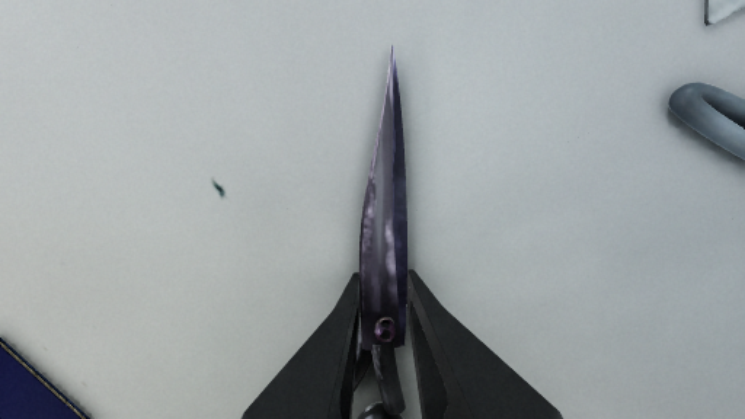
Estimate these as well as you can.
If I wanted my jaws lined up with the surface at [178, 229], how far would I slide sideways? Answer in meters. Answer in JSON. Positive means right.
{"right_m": -0.108}
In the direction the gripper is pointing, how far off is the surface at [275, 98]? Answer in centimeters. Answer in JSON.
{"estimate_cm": 4.1}
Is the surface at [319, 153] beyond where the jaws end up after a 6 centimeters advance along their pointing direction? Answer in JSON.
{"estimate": false}
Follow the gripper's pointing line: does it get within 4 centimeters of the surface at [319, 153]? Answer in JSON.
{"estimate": false}
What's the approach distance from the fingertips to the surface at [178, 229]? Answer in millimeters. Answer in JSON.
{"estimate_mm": 15}
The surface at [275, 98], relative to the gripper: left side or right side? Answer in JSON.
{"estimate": "left"}
